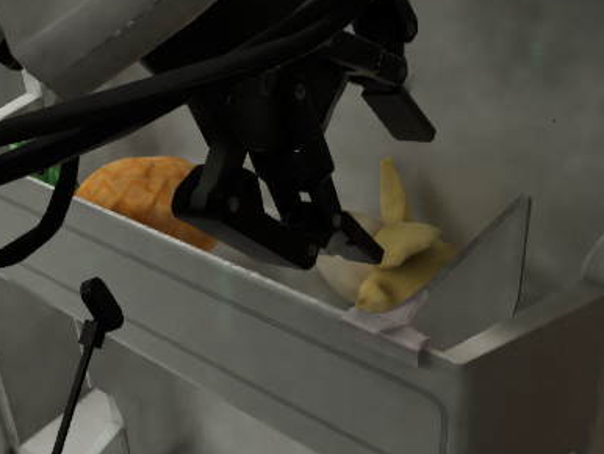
Of the point at (197,30) and the point at (155,448), the one sitting further away is the point at (155,448).
The range from the camera to the point at (600,409) is 39.1 centimetres.
The estimated depth of the point at (510,357) from the camera is 33.4 centimetres.
From the lens, the point at (149,245) is about 42.6 centimetres away.
Looking through the camera, the point at (391,434) is about 36.2 centimetres away.
The actual distance between the point at (149,245) and the point at (197,30) is close to 19.0 centimetres.
